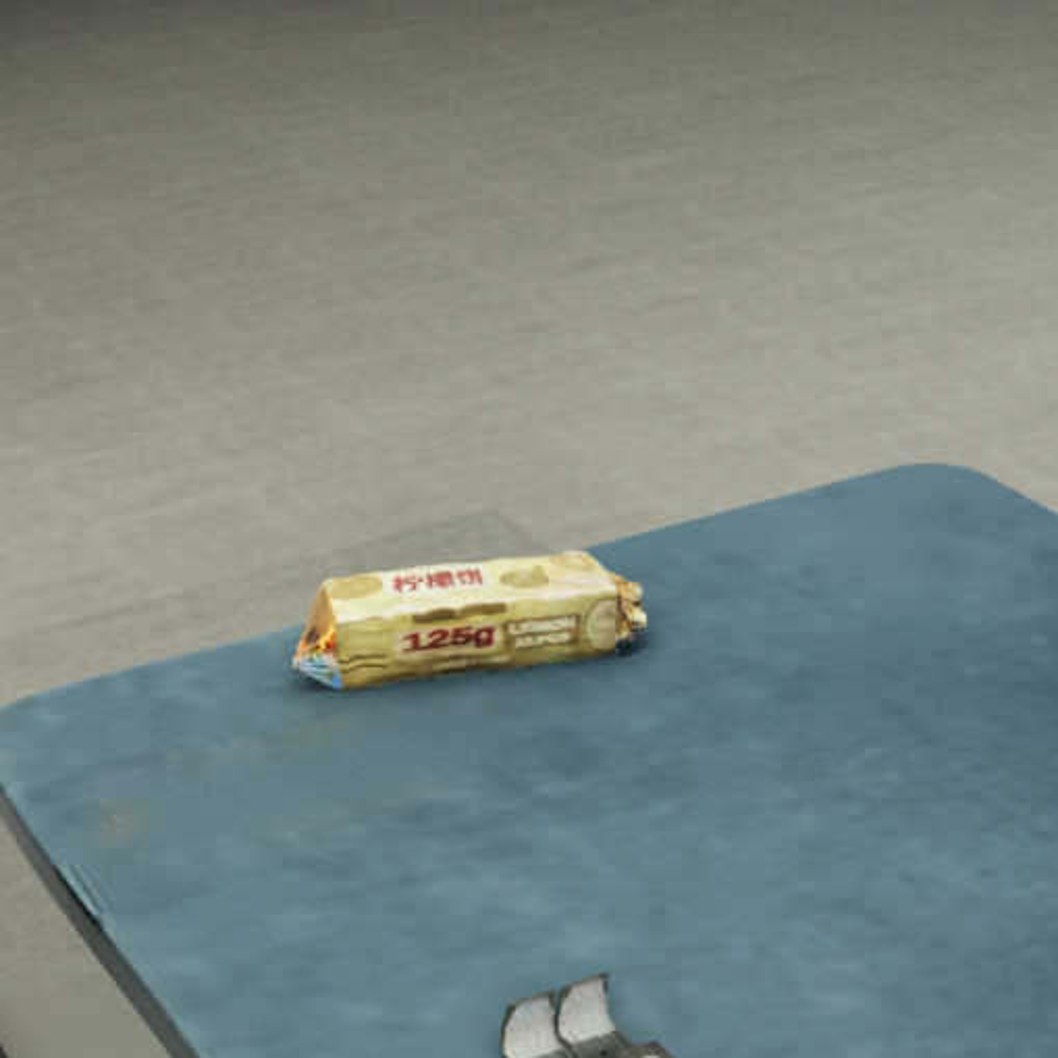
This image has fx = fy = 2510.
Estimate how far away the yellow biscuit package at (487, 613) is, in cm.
157.1
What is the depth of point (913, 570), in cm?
161.8
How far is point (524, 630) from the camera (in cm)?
151.4
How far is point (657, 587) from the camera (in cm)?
161.7
